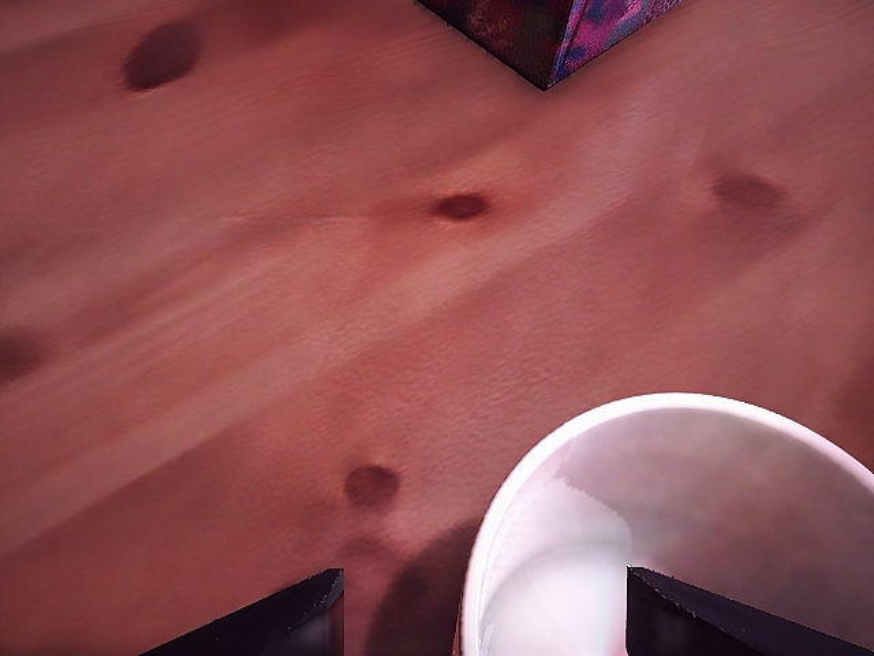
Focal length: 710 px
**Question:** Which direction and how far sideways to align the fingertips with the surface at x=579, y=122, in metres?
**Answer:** It comes to 0.050 m to the right.

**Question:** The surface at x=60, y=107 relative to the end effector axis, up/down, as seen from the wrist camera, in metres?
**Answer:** Roughly 0.105 m up.

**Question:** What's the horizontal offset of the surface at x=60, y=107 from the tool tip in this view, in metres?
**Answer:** Should be 0.143 m to the left.

